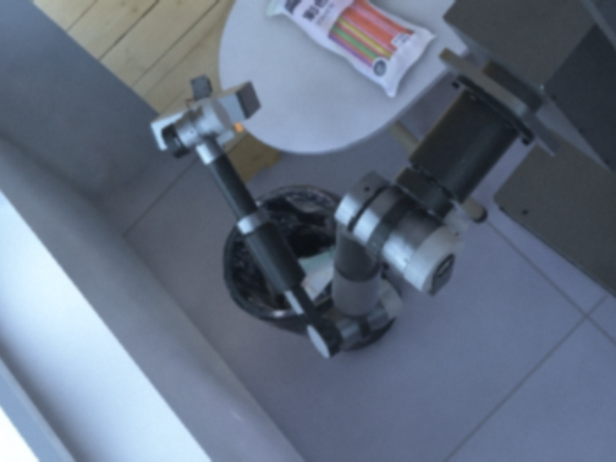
camera depth of pixel <534, 335>:
3.61 m
depth at pixel <417, 266>:
2.73 m
spatial distance pixel <10, 58> to pixel <534, 335>:
1.00 m
